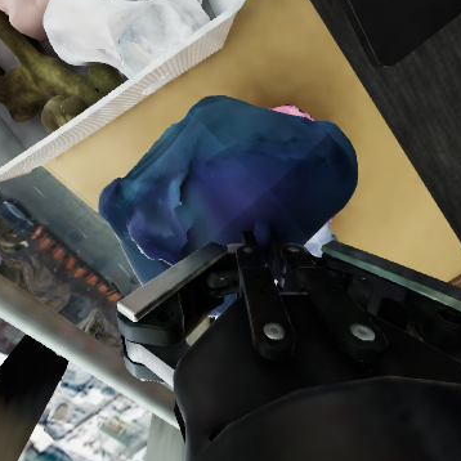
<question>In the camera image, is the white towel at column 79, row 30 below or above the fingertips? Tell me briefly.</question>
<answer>In the camera image, the white towel at column 79, row 30 is above the fingertips.</answer>
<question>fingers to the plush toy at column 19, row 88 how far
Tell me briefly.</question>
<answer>366 mm away.</answer>
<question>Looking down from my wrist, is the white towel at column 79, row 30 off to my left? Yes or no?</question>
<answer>Yes</answer>
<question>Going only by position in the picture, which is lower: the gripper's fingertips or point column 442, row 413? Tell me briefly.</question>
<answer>In the picture, point column 442, row 413 appears lower than the gripper's fingertips.</answer>
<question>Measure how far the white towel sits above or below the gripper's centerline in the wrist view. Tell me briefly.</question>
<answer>A correction of 177 mm up.</answer>
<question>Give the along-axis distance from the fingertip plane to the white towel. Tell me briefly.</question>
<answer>Roughly 198 mm.</answer>
